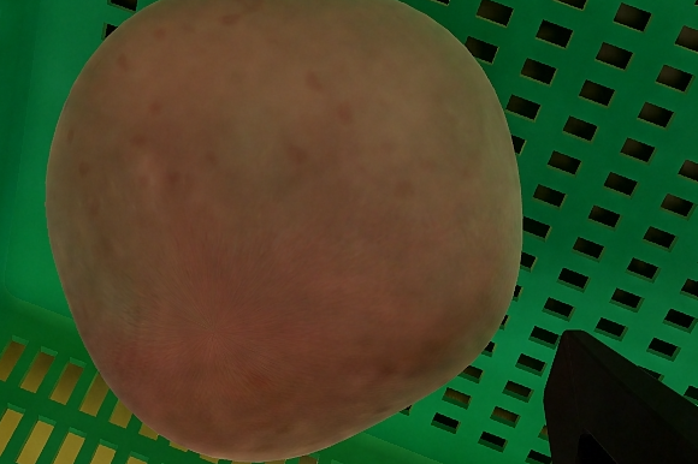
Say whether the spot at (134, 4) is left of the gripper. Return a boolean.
true
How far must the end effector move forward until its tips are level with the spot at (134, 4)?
0.087 m
